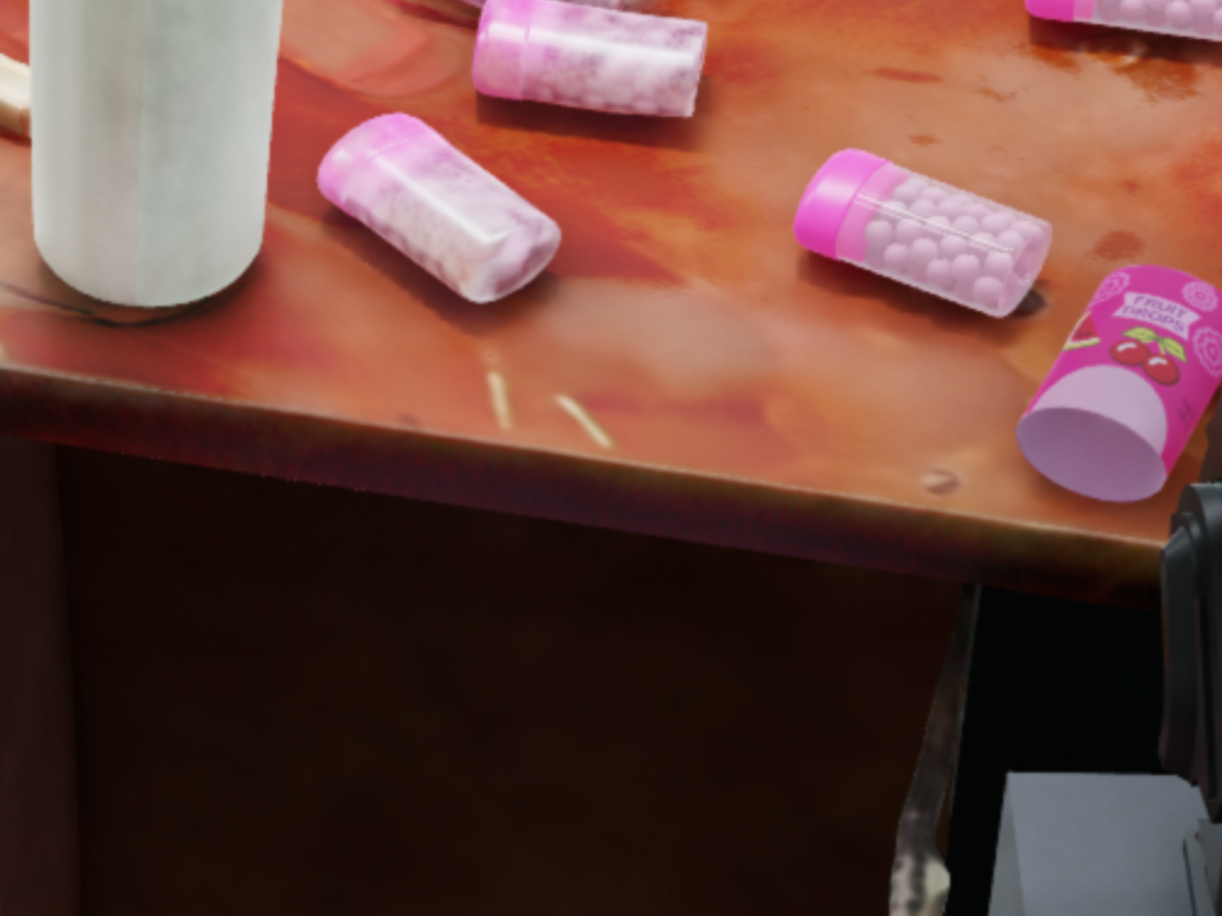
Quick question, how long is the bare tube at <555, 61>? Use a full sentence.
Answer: From one end to the other, the bare tube at <555, 61> is roughly 0.06 m.
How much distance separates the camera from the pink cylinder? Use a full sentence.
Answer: Looking through the camera, the pink cylinder is about 1.61 m away.
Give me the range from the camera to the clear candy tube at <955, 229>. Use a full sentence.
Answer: The clear candy tube at <955, 229> lies at roughly 1.66 m from the camera.
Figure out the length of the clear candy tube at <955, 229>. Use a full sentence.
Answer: Tip to tip, the clear candy tube at <955, 229> measures about 0.07 m.
